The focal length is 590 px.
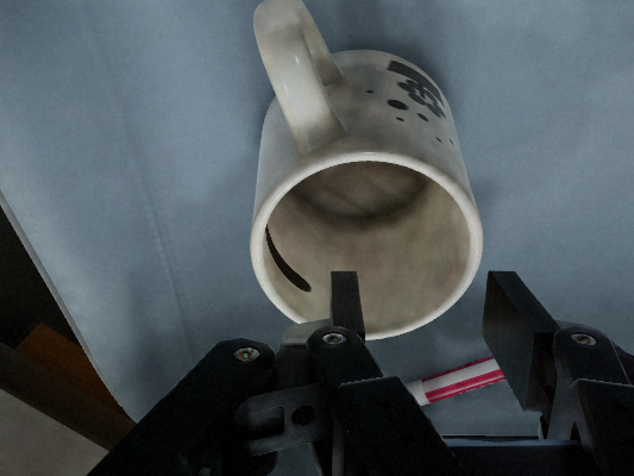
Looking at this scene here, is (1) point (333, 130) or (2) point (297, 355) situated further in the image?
(1) point (333, 130)

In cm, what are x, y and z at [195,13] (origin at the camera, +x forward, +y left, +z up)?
(26.6, 5.5, 10.2)

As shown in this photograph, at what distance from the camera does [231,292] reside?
360 millimetres

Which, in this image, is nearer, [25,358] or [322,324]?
[322,324]

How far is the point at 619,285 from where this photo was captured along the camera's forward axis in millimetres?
345

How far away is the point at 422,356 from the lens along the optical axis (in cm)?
38.5

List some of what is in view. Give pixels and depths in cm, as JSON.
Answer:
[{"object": "white mug", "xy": [370, 186], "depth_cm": 31.3}]

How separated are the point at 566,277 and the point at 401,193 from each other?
0.380 ft

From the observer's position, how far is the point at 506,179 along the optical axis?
0.313 m

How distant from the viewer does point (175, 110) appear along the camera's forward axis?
29.1cm

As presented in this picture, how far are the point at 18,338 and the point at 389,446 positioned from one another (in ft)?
4.449

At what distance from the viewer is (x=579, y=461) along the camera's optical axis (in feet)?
0.312

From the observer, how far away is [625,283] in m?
0.345

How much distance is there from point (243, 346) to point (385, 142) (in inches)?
4.11

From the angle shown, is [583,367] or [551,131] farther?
[551,131]

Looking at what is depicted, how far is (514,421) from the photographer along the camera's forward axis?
0.423 meters

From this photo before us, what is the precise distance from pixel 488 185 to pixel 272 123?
0.127 m

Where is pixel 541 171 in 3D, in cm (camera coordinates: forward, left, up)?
(30.9, -11.8, 3.5)
